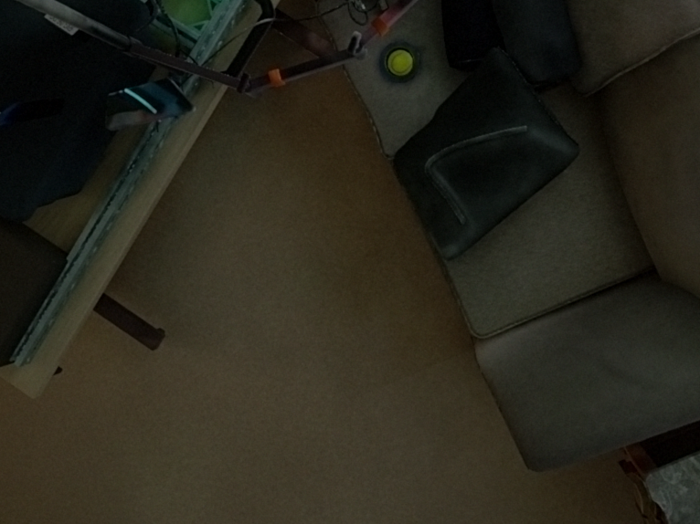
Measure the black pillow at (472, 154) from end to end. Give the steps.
Physical size ≈ 40.5 cm
Edges: (412, 204), (541, 98)
Size in the image = √((541 − 412)² + (204 − 98)²) = 167 px
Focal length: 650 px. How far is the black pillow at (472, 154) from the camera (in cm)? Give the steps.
Distance = focal length × physical size ÷ size in the image = 650 × 40.5 ÷ 167 = 157.6 cm
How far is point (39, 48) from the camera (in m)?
1.318
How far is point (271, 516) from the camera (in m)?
2.245
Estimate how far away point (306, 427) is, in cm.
222.5
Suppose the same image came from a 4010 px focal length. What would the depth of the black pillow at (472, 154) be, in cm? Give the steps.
Distance = focal length × physical size ÷ size in the image = 4010 × 40.5 ÷ 167 = 972.5 cm
